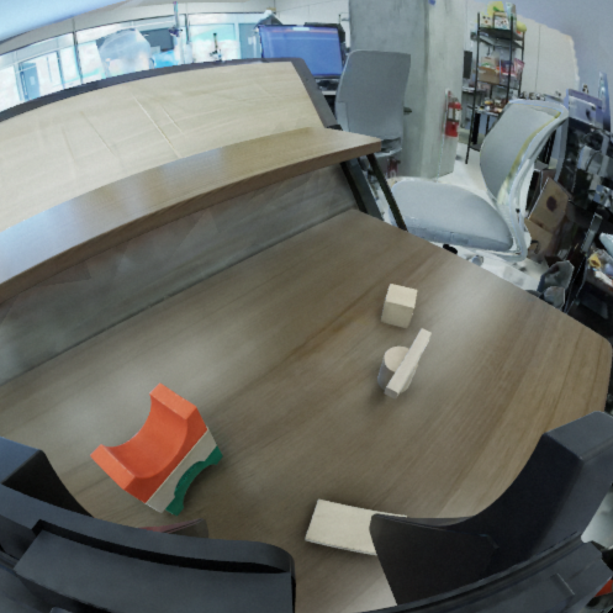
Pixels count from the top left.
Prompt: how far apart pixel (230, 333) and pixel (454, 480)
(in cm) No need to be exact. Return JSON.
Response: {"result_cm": 24}

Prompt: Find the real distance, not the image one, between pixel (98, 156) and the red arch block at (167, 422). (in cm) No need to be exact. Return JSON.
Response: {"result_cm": 34}

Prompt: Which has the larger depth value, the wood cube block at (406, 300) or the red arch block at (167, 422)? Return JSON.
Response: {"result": "wood cube block"}

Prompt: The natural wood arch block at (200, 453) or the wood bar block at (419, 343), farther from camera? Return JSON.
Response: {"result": "wood bar block"}

